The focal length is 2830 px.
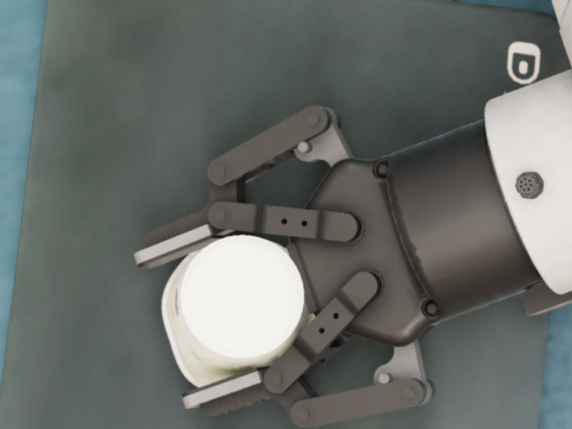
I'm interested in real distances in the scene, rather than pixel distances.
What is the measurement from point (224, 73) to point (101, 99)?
0.058 m

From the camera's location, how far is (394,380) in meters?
1.213

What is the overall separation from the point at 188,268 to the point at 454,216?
4.81 inches

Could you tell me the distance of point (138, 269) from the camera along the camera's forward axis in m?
1.298

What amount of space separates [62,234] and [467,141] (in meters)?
0.215

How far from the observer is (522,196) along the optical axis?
1.159 metres

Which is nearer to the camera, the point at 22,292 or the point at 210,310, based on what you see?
the point at 210,310

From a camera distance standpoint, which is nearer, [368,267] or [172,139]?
[368,267]

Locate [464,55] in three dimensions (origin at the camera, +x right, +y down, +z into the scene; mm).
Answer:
(83, -74, 1313)

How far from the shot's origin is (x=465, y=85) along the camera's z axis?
131.2 cm

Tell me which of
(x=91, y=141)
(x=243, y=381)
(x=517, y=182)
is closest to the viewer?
(x=517, y=182)

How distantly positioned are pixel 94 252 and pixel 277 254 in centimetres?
11.4

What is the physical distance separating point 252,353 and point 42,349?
0.406 feet

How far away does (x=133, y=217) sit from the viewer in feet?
4.269

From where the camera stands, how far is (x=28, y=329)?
1.294m

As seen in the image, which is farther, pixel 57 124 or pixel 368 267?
pixel 57 124

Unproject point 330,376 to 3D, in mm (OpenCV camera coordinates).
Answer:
(20, 74, 1293)

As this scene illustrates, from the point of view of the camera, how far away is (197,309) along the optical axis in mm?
1217

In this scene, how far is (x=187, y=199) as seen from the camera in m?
1.303

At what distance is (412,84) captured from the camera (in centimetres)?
131.1

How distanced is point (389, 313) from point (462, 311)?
3.1cm

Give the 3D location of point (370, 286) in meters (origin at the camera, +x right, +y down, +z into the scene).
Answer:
(0.036, 0.030, 1.201)

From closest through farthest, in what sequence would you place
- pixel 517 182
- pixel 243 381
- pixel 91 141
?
pixel 517 182, pixel 243 381, pixel 91 141
